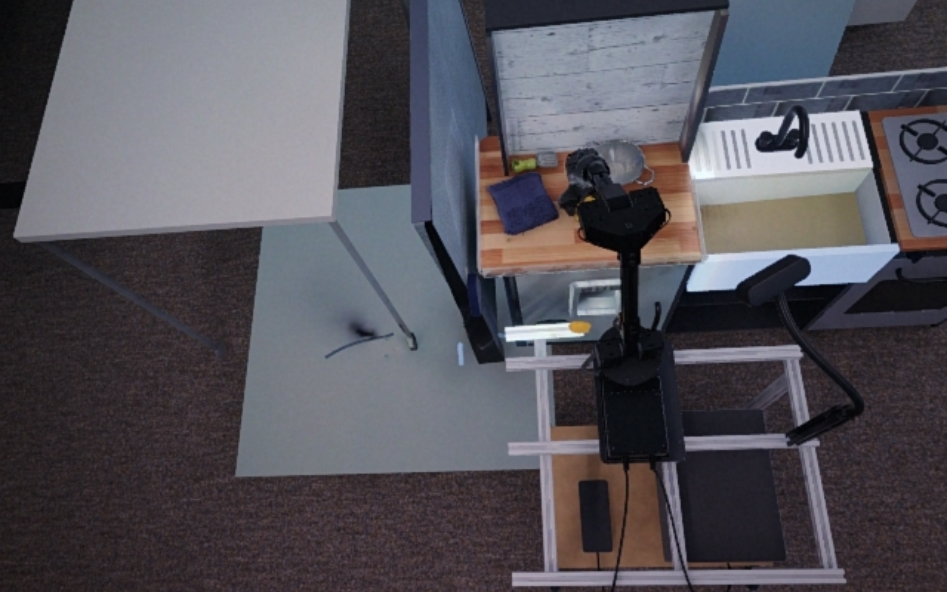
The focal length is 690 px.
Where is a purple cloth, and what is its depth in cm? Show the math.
Pixel: (526, 197)
Opposite edges: (498, 213), (547, 193)
Span in pixels = √((547 - 498)² + (213 - 193)²) = 53 px
Physical span ≈ 9.8 cm
Distance from the camera = focal length × physical span / span in pixels = 690 × 9.8 / 53 = 127.6 cm
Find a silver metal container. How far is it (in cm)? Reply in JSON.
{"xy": [622, 165], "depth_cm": 129.4}
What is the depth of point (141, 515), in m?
1.70
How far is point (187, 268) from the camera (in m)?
1.94
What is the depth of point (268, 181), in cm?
112.3
